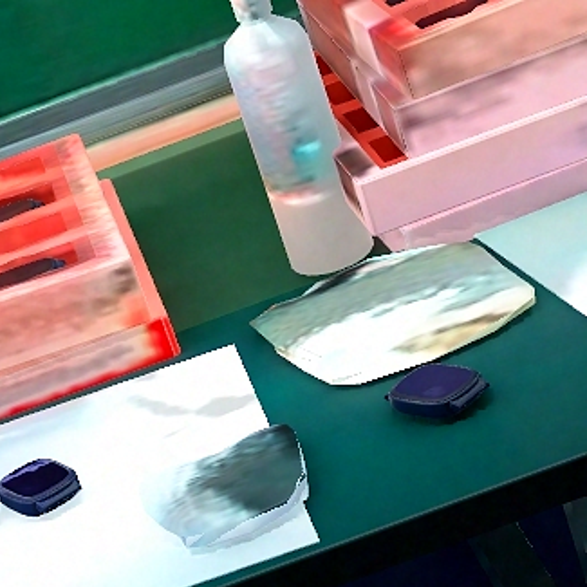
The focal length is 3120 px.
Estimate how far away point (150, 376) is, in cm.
196.3
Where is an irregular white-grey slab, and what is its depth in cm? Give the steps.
Position in the image: (185, 501)
Endpoints: (156, 521), (304, 462)
Apparent size = sqrt((304 - 156)^2 + (521 - 462)^2) = 159 px
True size: about 9.0 cm
Distance = focal length * true size / apparent size = 3120 * 9.0 / 159 = 176.6 cm
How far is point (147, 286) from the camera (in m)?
2.032
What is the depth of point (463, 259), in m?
1.942
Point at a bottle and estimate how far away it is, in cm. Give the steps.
Position in the image: (268, 98)
Endpoints: (251, 146), (333, 119)
Apparent size = sqrt((333 - 251)^2 + (146 - 119)^2) = 86 px
True size: about 5.6 cm
Distance = focal length * true size / apparent size = 3120 * 5.6 / 86 = 203.2 cm
